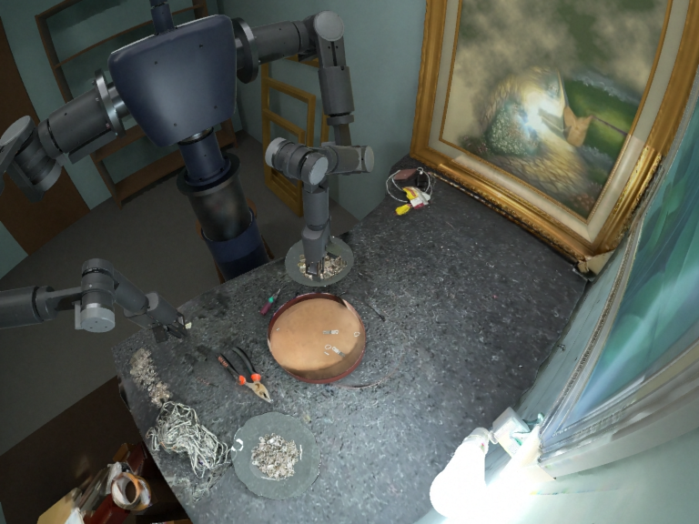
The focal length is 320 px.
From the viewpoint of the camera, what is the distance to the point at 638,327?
0.228 m

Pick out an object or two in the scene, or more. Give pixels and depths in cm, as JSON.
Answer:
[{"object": "tangled white cord", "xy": [195, 443], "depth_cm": 53.2}, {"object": "white rounded fixture", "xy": [458, 484], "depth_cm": 29.4}, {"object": "round brown tray", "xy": [293, 350], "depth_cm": 70.1}, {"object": "translucent plate", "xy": [290, 255], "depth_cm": 86.1}]

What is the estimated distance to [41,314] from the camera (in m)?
0.309

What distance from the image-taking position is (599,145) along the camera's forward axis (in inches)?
24.41

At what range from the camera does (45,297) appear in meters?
0.314

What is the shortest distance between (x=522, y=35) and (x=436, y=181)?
1.963ft

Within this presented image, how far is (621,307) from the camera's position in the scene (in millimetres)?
341

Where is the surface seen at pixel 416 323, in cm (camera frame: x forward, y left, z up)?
(74.0, -16.0, -14.7)

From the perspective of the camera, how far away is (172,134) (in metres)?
0.570

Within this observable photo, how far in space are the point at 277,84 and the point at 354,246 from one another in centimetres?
139.5

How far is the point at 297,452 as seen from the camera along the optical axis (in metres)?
0.552

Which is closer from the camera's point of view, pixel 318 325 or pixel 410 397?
pixel 410 397

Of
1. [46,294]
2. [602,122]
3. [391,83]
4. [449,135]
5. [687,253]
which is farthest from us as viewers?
[391,83]

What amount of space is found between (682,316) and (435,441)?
1.777 ft

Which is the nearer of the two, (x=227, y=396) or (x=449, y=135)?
(x=227, y=396)

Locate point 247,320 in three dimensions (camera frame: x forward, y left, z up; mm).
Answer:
(758, 256, -147)

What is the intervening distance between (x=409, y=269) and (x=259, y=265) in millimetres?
493

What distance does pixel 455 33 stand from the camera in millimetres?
778
